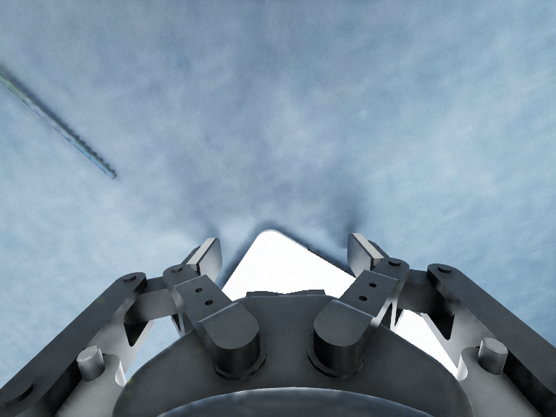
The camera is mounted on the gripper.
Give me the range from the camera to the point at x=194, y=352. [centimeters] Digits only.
6.0
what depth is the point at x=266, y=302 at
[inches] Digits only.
3.1
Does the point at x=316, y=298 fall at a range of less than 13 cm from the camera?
Yes.
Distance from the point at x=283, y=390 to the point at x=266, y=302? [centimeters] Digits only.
5.4
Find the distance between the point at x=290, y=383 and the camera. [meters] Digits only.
0.051
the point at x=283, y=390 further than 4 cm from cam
No.
